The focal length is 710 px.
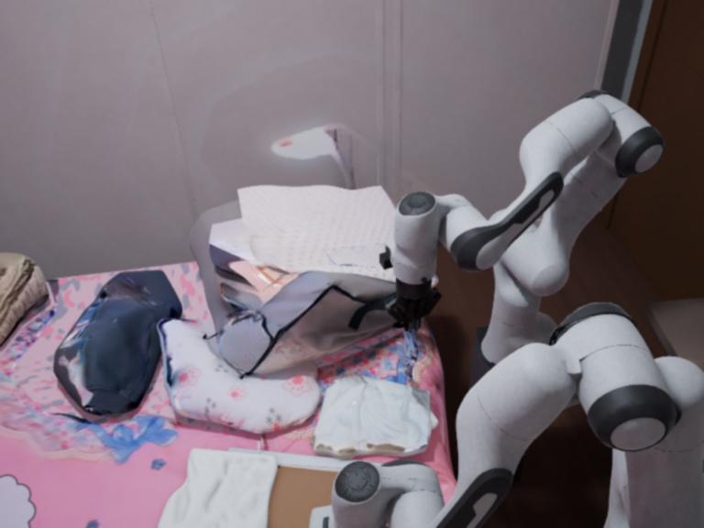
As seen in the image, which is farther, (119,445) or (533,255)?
(119,445)

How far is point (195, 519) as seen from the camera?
1.507 meters

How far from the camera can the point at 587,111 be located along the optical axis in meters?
1.360

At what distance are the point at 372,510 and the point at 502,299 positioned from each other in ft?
2.433

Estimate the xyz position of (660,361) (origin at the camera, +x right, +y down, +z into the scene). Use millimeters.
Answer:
(430, 136, 983)

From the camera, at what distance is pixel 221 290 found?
1743 millimetres

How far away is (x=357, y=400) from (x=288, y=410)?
0.558 ft

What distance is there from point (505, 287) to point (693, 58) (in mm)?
1225

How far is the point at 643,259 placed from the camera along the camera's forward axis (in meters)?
2.800

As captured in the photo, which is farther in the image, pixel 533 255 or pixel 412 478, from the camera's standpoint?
pixel 533 255

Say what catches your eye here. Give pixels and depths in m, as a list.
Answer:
- light blue cloth [408, 357]: 1.644 m
- white pillow [261, 408]: 1.685 m

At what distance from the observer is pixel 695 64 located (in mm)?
2303

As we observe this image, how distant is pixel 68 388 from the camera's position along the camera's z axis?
172.5cm

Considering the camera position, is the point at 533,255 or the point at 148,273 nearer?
the point at 533,255

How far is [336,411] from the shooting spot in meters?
1.695

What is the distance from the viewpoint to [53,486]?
5.237ft

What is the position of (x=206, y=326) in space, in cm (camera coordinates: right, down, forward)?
(-37.9, 16.4, 184.2)

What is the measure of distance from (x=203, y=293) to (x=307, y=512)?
0.788 m
